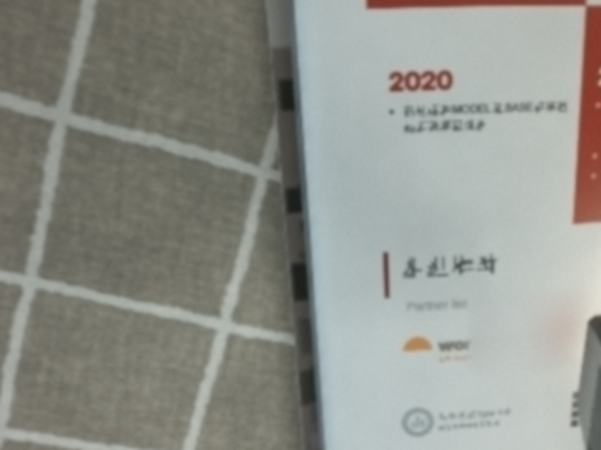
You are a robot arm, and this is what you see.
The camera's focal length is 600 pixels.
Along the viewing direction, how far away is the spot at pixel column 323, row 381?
It's roughly 14.8 cm from the lens.
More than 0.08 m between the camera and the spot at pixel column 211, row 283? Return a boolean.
True
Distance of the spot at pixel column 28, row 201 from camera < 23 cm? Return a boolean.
True
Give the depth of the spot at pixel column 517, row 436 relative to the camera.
About 14.5 cm from the camera.
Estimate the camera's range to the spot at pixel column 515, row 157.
I'd say 13.3 cm.
